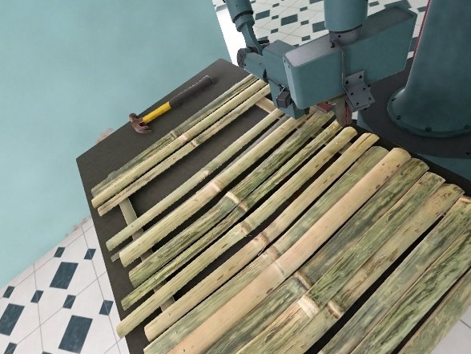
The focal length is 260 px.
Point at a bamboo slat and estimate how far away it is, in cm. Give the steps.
Position in the image: (317, 161)
Edge pixels: (117, 335), (355, 130)
Span in the image = sqrt((355 - 117)^2 + (335 - 130)^2) = 314 px
Physical span: about 60.3 cm
Depth = focal length * physical span / span in the image = 260 * 60.3 / 314 = 49.9 cm
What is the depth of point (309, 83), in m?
0.355
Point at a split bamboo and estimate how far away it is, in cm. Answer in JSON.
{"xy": [444, 262], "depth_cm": 36.3}
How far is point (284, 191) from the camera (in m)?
0.517
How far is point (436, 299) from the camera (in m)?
0.344
